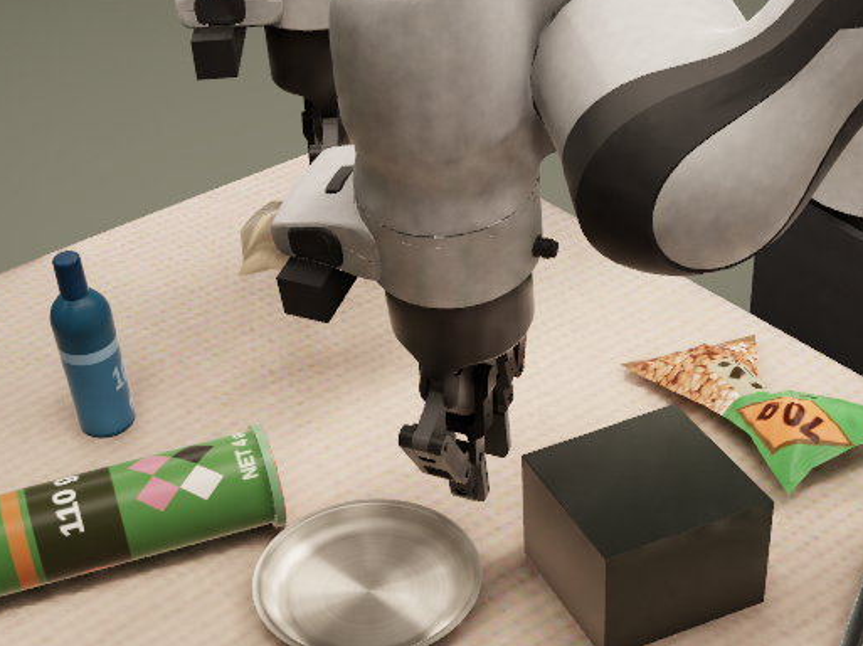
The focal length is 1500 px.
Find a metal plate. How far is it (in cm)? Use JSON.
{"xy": [407, 577], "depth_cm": 94.2}
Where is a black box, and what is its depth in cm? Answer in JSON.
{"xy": [609, 502], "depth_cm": 86.4}
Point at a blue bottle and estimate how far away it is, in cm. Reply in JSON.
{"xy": [100, 355], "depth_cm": 103.8}
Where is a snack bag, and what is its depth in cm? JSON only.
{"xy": [838, 428], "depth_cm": 98.2}
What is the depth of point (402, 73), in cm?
61.6
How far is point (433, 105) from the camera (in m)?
0.625
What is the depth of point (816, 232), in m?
1.259
